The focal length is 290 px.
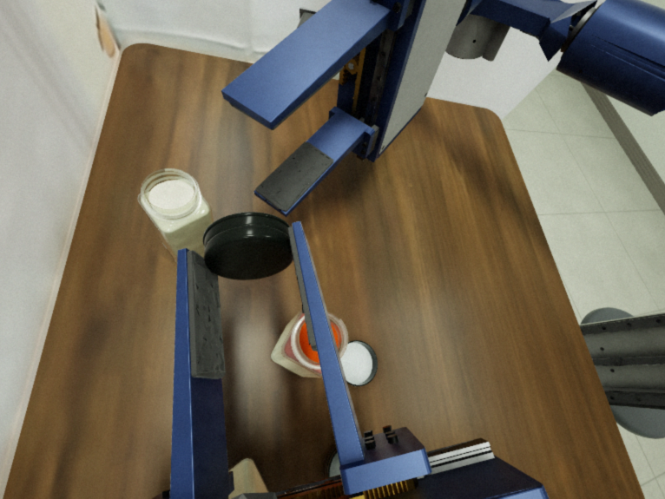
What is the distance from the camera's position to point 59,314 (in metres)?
0.242

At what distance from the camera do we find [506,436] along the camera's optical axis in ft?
1.013

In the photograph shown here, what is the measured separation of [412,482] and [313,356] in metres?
0.115

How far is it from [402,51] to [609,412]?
46.8 centimetres

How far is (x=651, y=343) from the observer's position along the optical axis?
0.506 m

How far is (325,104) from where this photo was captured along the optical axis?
16.50 inches

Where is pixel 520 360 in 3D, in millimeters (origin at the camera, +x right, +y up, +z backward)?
(224, -132, -348)

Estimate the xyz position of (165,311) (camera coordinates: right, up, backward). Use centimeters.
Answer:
(-15.0, -5.6, -26.4)

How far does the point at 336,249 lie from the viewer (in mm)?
336

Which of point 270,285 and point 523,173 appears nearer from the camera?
point 270,285

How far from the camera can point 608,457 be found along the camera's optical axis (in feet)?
1.090

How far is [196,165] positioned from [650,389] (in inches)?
31.49

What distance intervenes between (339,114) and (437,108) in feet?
1.144

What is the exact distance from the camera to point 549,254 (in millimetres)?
430

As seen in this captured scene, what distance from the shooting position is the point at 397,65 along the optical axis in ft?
0.572

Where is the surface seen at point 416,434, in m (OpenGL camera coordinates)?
(0.081, -0.179, -0.284)

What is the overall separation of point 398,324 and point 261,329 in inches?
5.74

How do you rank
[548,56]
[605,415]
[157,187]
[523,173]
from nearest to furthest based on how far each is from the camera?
[157,187], [548,56], [605,415], [523,173]

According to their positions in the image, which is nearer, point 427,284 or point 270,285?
point 270,285

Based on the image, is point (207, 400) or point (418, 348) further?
point (418, 348)

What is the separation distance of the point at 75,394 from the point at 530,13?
497mm

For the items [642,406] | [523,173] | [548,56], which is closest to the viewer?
[548,56]

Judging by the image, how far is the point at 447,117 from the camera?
486mm
